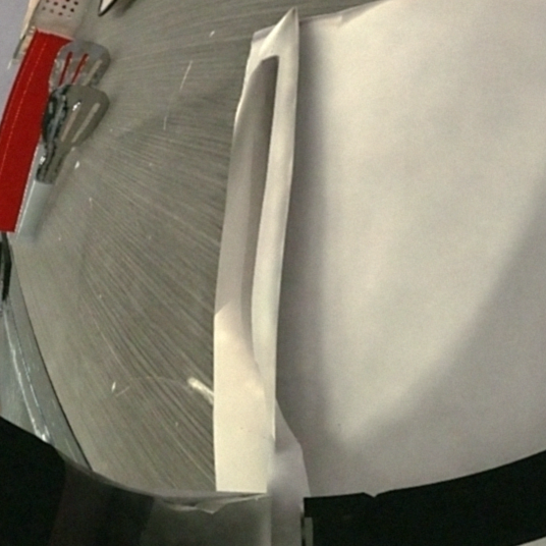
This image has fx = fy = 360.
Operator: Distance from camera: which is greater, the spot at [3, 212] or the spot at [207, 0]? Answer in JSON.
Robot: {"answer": "spot at [3, 212]"}
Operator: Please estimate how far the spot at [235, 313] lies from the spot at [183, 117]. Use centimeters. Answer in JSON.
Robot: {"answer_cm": 10.7}
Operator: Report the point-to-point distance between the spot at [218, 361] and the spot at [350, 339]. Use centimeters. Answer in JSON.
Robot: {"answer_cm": 4.5}
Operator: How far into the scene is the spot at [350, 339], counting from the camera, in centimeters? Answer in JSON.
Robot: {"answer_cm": 8.2}
